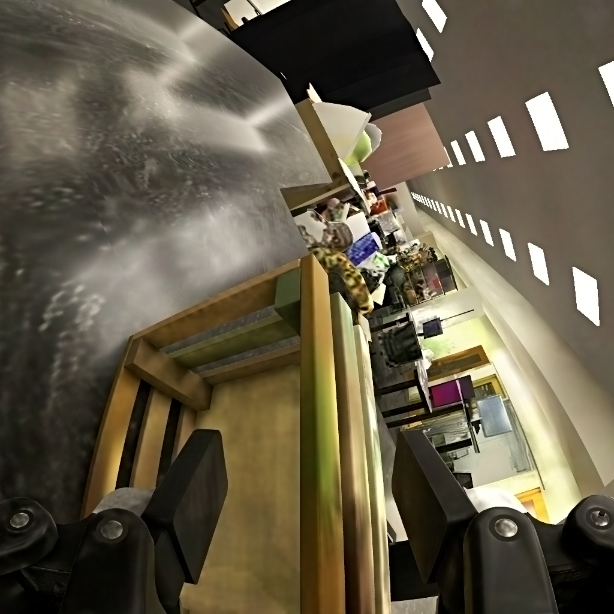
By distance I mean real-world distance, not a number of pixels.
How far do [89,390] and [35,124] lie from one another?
15.4 cm

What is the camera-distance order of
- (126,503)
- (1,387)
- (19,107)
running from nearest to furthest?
(126,503) < (1,387) < (19,107)

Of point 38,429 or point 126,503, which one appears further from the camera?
point 38,429

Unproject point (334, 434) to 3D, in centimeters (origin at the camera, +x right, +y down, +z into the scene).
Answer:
(0.7, 3.3, 7.8)

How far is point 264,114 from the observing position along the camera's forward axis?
1.688 ft

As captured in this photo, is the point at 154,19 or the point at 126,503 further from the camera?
the point at 154,19

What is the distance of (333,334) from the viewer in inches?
4.55

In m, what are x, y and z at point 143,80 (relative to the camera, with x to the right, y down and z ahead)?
(-0.152, -0.210, 0.215)

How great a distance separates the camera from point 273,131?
1.735 ft

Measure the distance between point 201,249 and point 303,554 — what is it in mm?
225

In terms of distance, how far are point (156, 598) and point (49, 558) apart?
0.021 metres

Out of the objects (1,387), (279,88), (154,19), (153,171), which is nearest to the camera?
(1,387)

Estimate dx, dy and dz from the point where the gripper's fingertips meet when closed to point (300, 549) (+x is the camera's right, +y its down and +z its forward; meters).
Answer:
(-0.002, 0.008, -0.030)

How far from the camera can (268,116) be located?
0.539m

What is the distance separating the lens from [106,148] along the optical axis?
0.545 feet

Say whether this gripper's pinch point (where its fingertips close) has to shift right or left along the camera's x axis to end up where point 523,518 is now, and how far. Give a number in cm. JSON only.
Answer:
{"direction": "right", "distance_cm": 3.5}

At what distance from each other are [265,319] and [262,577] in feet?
0.375

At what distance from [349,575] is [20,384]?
137mm

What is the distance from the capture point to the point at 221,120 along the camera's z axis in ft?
1.122

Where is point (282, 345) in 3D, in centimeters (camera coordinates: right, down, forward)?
(-2.4, 3.7, 30.8)

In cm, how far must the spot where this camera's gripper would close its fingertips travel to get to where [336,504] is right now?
2.0

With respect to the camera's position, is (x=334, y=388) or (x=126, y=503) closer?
(x=126, y=503)

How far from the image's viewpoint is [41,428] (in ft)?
0.303

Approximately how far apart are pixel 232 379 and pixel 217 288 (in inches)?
3.66

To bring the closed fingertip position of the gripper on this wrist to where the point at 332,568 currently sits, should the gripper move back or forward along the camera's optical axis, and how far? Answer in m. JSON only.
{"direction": "back", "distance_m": 0.031}

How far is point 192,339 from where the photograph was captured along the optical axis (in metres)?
0.199

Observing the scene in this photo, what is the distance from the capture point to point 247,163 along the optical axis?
373mm
